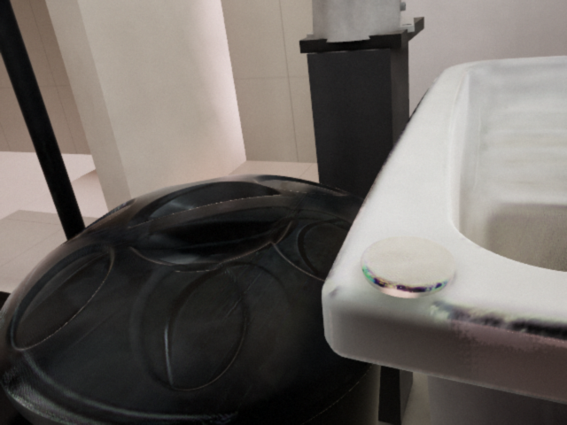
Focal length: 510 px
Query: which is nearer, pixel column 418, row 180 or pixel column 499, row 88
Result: pixel column 418, row 180
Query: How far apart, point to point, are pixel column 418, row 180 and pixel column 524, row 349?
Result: 131 millimetres
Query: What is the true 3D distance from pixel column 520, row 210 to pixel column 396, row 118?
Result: 434 millimetres
